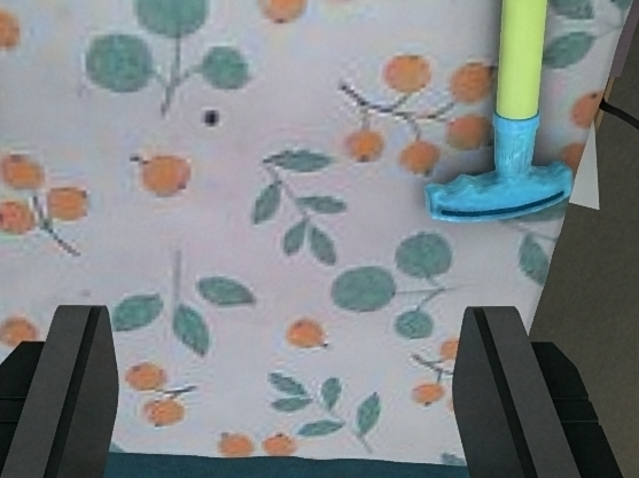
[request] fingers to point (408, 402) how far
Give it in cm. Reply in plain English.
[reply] Measured from the fingertips, point (408, 402) is 41.0 centimetres away.
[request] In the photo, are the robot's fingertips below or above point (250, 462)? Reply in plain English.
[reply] In the photo, the robot's fingertips are above point (250, 462).
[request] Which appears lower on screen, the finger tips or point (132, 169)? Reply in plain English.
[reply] The finger tips are lower in the photo.
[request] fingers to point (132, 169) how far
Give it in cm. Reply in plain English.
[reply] Measured from the fingertips, point (132, 169) is 31.2 centimetres away.
